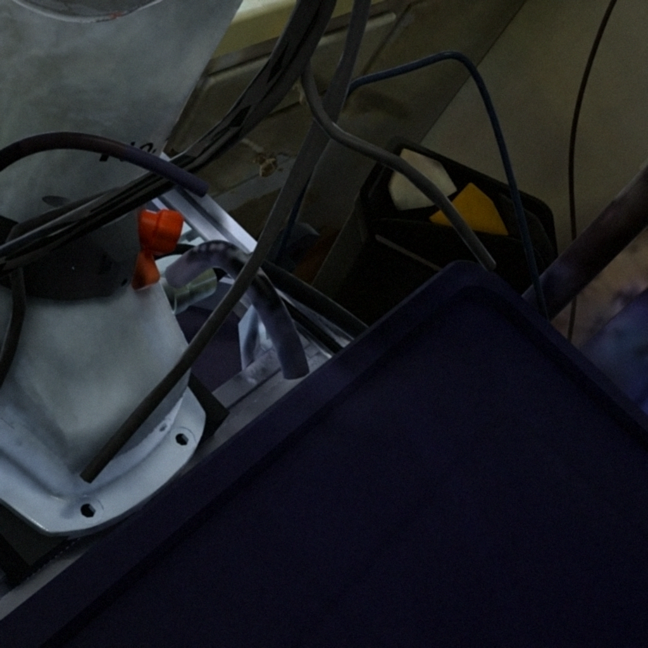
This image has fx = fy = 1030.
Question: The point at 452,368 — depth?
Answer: About 0.624m

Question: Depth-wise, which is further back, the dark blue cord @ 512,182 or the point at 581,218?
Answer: The point at 581,218

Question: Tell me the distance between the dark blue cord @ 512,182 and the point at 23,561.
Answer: About 0.385m

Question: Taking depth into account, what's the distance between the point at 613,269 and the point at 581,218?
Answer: About 0.695m

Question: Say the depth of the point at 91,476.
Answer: About 0.535m

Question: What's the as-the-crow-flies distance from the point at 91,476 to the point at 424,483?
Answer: About 0.177m

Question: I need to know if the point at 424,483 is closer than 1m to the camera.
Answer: Yep

